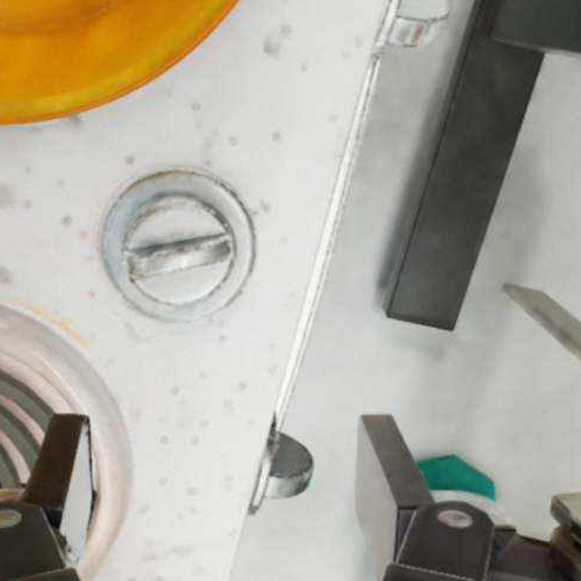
Question: Is the gap between the camera and the oven knob at (288,471) smaller than 30 in? Answer in JSON.
Answer: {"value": true}

Question: Along the viewing direction, how far away is the point at (21,466) (inches)? Answer in JSON.
Answer: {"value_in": 12.9}

Question: What's the depth to the stove knob at (167,256) (inches)? Answer in JSON.
Answer: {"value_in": 11.6}

Question: Estimate depth: the point at (460,176). Use inches. Answer in JSON.
Answer: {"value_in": 32.9}

Question: How far away does the point at (101,39) sit from the point where this was shot (inches)? Answer in JSON.
Answer: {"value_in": 10.3}

Question: What's the z-distance of the point at (560,78) from the camera (inches)? Answer in JSON.
Answer: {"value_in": 34.7}

Question: Taking 6 in as the threshold, is the point at (222,178) beyond it from the camera? Answer in JSON.
Answer: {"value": true}

Question: Depth estimate for the point at (54,457), please. Use inches. Answer in JSON.
Answer: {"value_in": 6.2}

